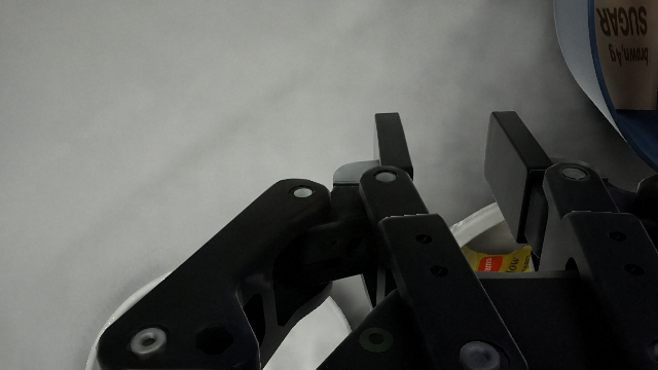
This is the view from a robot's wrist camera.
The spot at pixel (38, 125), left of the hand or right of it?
Left

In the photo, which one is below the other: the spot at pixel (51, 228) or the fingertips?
The spot at pixel (51, 228)

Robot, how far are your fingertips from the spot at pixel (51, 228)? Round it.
0.17 meters

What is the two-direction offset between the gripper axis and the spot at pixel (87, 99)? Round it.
Left by 0.13 meters, down by 0.01 meters

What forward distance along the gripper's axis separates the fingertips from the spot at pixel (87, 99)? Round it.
0.06 meters

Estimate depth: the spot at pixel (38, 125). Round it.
0.23 meters

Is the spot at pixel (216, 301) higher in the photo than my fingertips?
No

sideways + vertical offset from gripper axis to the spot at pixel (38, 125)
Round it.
Left by 0.15 meters, down by 0.02 meters

